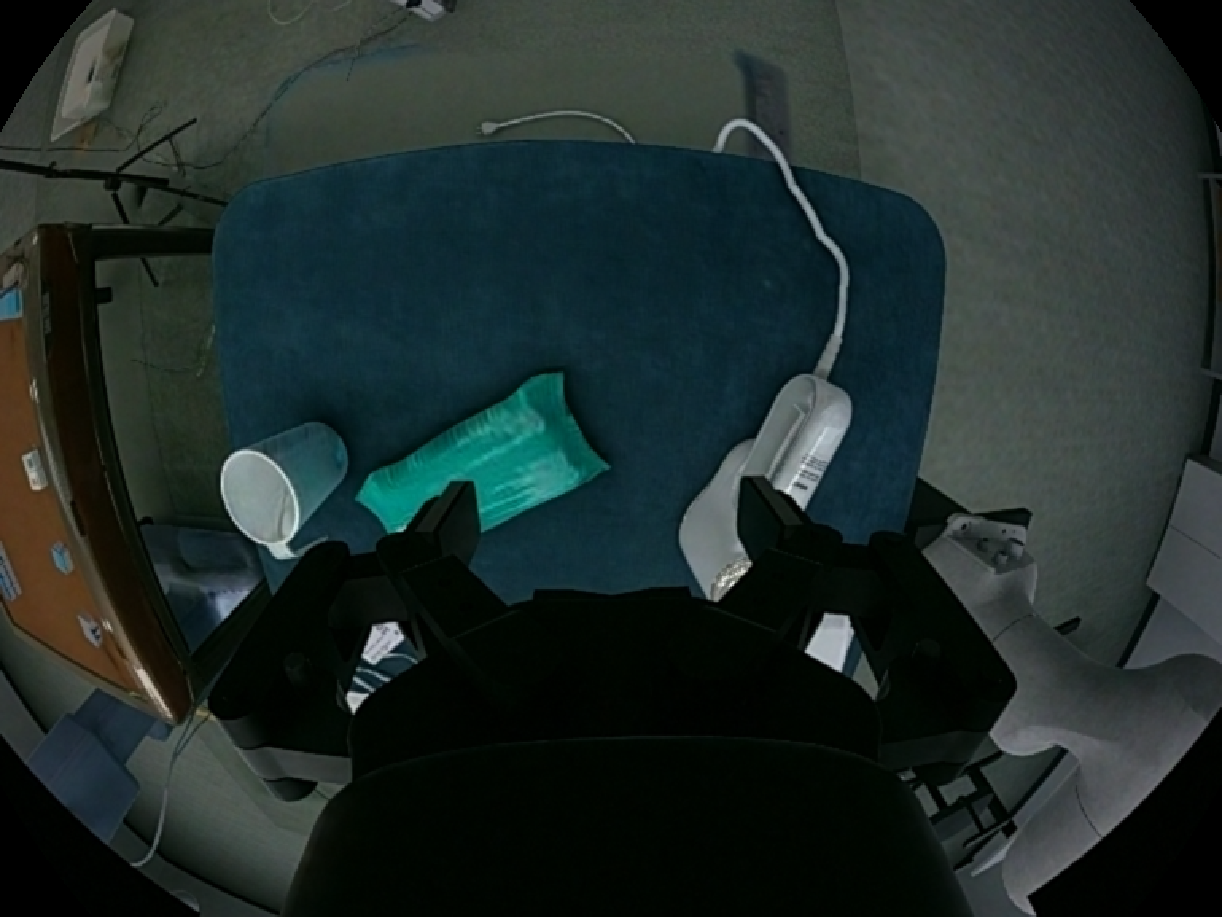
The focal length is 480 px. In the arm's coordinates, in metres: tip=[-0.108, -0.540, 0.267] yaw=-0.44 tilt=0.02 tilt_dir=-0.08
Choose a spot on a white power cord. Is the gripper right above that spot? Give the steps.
White power cord: pixel (745, 123)
Where the gripper would land: (598, 378)
Error right in the image ~ 0.120 m
Error up in the image ~ 0.211 m
Image right, in the arm's axes = (cos(yaw), sin(yaw)) = (cos(-0.44), sin(-0.44)) = (0.905, -0.426)
Image up, in the arm's axes = (-sin(yaw), cos(yaw)) = (0.426, 0.905)
Move = error right * image right + error up * image up = 0.120 * (0.905, -0.426) + 0.211 * (0.426, 0.905) = (0.198, 0.140) m
Target = tip + move = (-0.108, -0.540) + (0.198, 0.140) = (0.090, -0.400) m
Length of the move = sqrt(0.198**2 + 0.140**2) = 0.242 m
Lined up (within 0.02 m)? 0.242 >= 0.02, so no
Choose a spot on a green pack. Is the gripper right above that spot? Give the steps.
Green pack: pixel (521, 460)
Where the gripper would land: (598, 378)
Error right in the image ~ -0.059 m
Error up in the image ~ -0.053 m
Image right, in the arm's axes = (cos(yaw), sin(yaw)) = (cos(-0.44), sin(-0.44)) = (0.905, -0.426)
Image up, in the arm's axes = (-sin(yaw), cos(yaw)) = (0.426, 0.905)
Move = error right * image right + error up * image up = -0.059 * (0.905, -0.426) + (-0.053) * (0.426, 0.905) = (-0.076, -0.023) m
Target = tip + move = (-0.108, -0.540) + (-0.076, -0.023) = (-0.184, -0.563) m
Length of the move = sqrt((-0.076)**2 + (-0.023)**2) = 0.079 m
Lined up (within 0.02 m)? 0.079 >= 0.02, so no
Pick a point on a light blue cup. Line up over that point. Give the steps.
Light blue cup: pixel (303, 476)
Where the gripper would land: (598, 378)
Error right in the image ~ -0.219 m
Error up in the image ~ -0.044 m
Image right, in the arm's axes = (cos(yaw), sin(yaw)) = (cos(-0.44), sin(-0.44)) = (0.905, -0.426)
Image up, in the arm's axes = (-sin(yaw), cos(yaw)) = (0.426, 0.905)
Move = error right * image right + error up * image up = -0.219 * (0.905, -0.426) + (-0.044) * (0.426, 0.905) = (-0.217, 0.053) m
Target = tip + move = (-0.108, -0.540) + (-0.217, 0.053) = (-0.325, -0.487) m
Length of the move = sqrt((-0.217)**2 + 0.053**2) = 0.223 m
Already lined up (within 0.02 m)? 0.223 >= 0.02, so no
